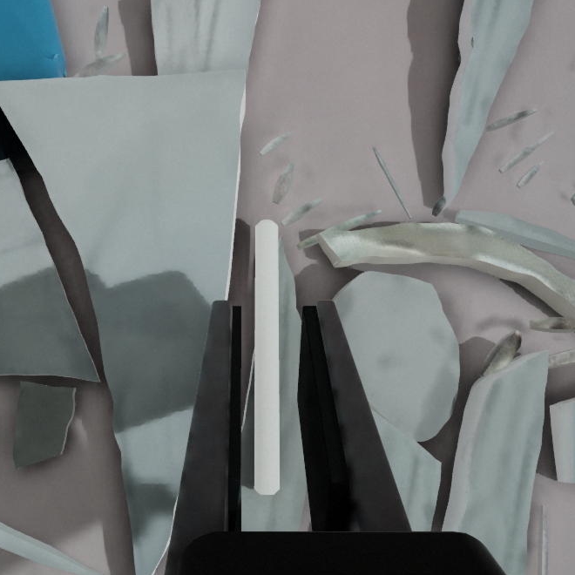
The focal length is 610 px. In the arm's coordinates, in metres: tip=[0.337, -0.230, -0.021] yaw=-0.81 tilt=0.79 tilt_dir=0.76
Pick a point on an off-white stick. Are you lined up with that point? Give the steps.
Off-white stick: at (270, 314)
Spot straight below the gripper: (267, 368)
Error right in the image ≈ 0.001 m
Error up in the image ≈ 0.016 m
Image right, in the arm's axes = (cos(yaw), sin(yaw)) = (cos(-0.81), sin(-0.81)) = (0.689, -0.724)
Image up, in the arm's axes = (-sin(yaw), cos(yaw)) = (0.724, 0.689)
Move = error right * image right + error up * image up = 0.001 * (0.689, -0.724) + 0.016 * (0.724, 0.689) = (0.012, 0.010) m
Goal = tip + move = (0.337, -0.230) + (0.012, 0.010) = (0.349, -0.220) m
Distance to move = sqrt(0.012^2 + 0.010^2) = 0.016 m
Lined up (within 0.02 m)? 0.016 < 0.02, so yes
